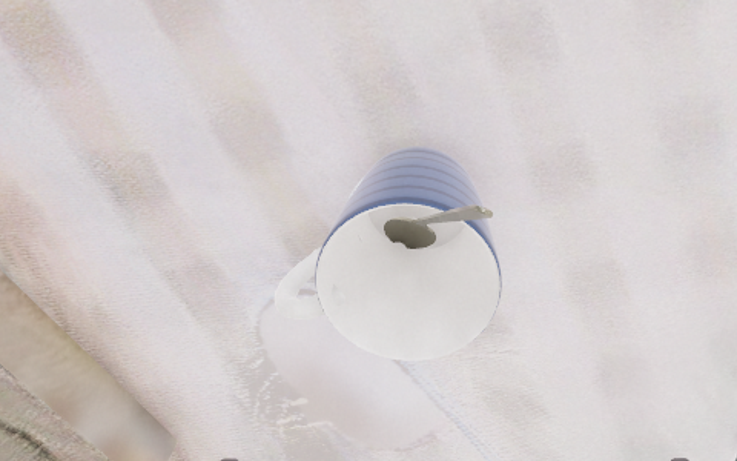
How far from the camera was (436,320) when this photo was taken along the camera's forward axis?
32.4 centimetres

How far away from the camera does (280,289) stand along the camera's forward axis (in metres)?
0.333

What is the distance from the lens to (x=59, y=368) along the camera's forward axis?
419 mm

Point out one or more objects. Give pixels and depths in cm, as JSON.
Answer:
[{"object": "blue mug", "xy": [462, 292], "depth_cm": 32.9}, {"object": "spoon", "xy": [409, 237], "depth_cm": 36.9}]

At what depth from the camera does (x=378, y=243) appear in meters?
0.368

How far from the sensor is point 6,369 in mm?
391

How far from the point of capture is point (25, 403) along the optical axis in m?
0.400

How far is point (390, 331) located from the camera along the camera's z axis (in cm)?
32.0

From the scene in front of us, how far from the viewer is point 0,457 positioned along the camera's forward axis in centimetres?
42.3
